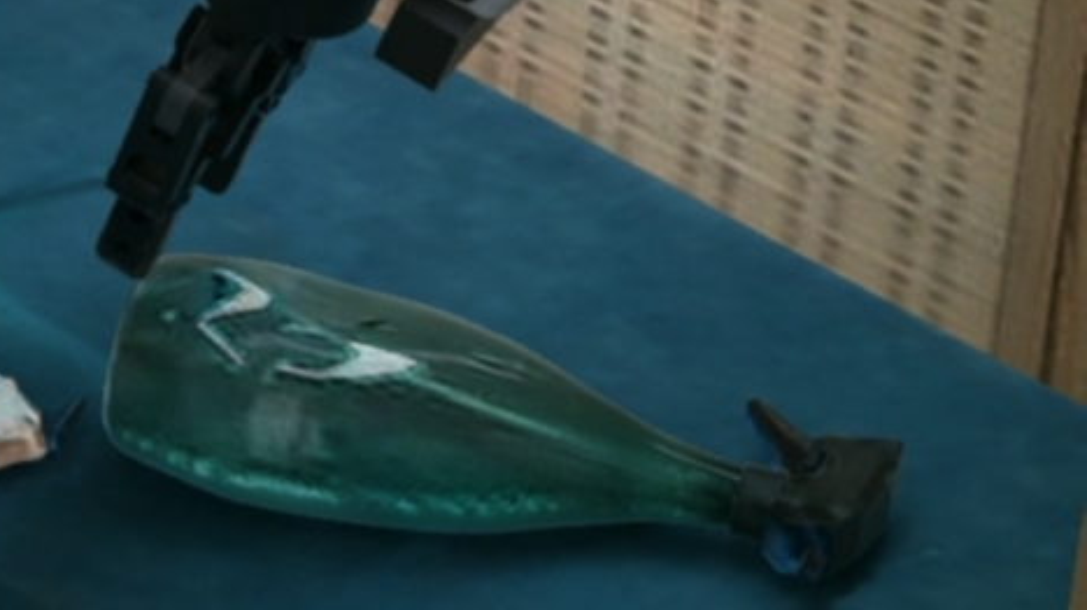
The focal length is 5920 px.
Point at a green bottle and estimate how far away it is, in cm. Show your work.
Pixel: (331, 415)
Opposite edges: (114, 346), (735, 502)
Span in the image = √((735 − 114)² + (502 − 346)²) = 640 px
True span ≈ 23.9 cm
Distance from the camera = focal length × true span ÷ span in the image = 5920 × 23.9 ÷ 640 = 221.1 cm
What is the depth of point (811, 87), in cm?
277.0
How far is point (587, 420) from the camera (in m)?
2.213
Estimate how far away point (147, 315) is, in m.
2.218
